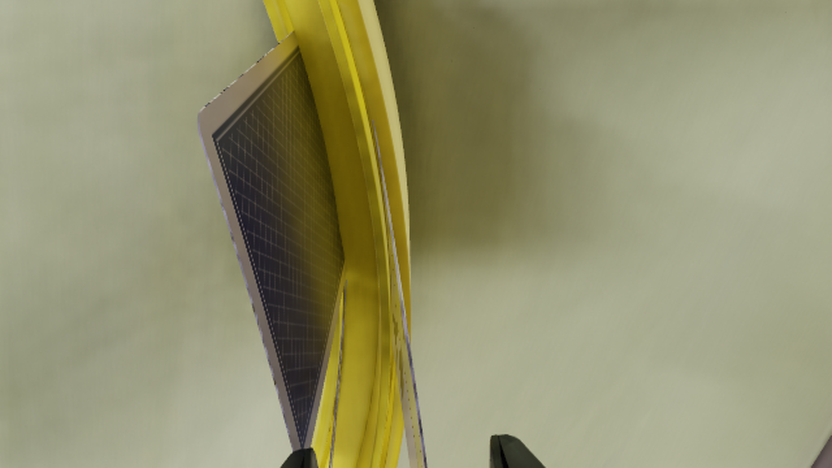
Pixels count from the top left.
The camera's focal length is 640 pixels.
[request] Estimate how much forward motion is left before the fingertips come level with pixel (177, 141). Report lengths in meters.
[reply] 0.105 m more.
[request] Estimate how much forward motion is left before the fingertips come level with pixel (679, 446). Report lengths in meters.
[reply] 0.104 m more.
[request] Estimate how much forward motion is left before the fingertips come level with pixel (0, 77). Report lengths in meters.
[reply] 0.105 m more.
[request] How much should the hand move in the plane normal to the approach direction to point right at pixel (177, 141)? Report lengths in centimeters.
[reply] The gripper should go 5.8 cm left and 2.3 cm up.
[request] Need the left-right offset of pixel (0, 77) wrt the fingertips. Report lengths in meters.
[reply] Maybe 0.101 m left.
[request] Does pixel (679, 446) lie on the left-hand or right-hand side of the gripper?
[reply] Right for pixel (679, 446).
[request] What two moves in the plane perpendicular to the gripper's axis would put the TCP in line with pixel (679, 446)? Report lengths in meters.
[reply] Shift 0.106 m right and 0.096 m down.
